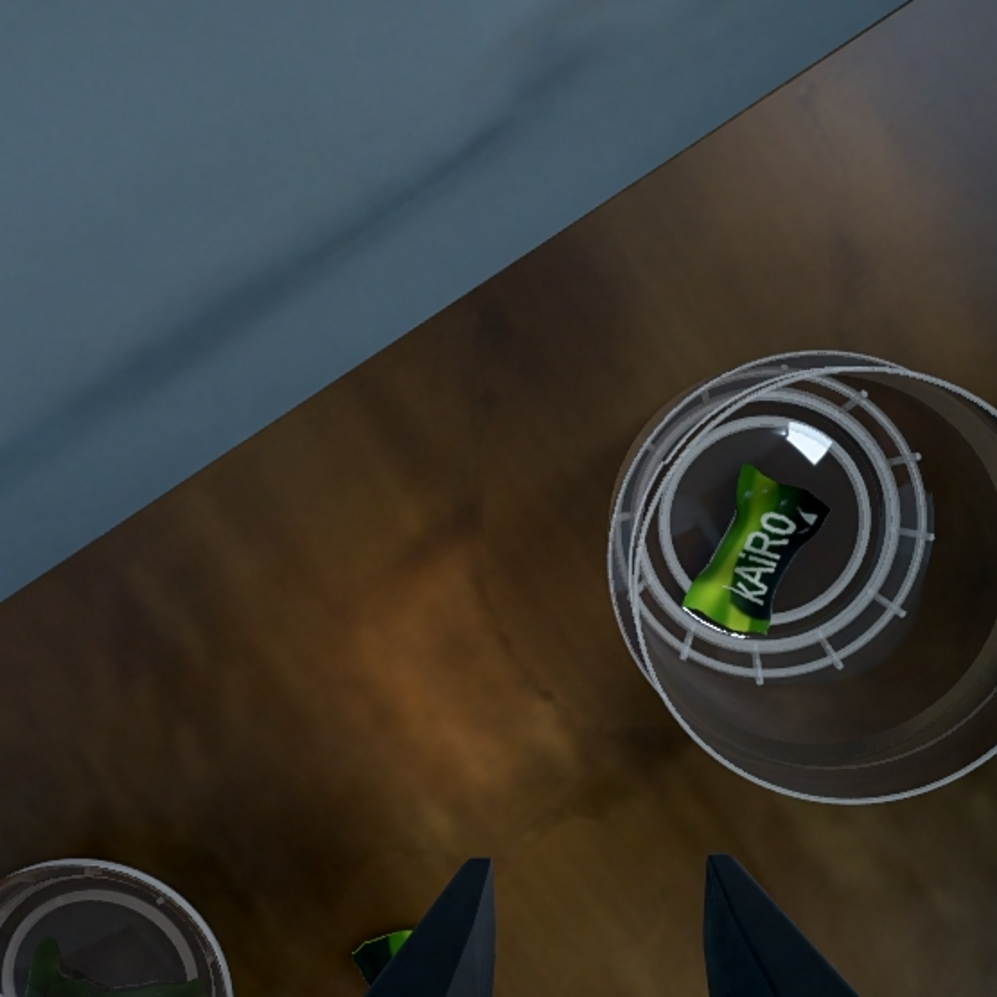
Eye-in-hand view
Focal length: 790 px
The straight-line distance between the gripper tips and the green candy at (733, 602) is 13.0 centimeters.
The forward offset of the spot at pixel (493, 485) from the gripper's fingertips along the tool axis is 14.0 centimeters.
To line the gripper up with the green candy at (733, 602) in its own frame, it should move 4.1 centimeters right and 1.8 centimeters down.
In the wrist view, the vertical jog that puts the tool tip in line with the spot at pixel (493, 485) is 1.1 centimeters up.
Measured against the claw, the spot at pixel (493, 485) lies left.
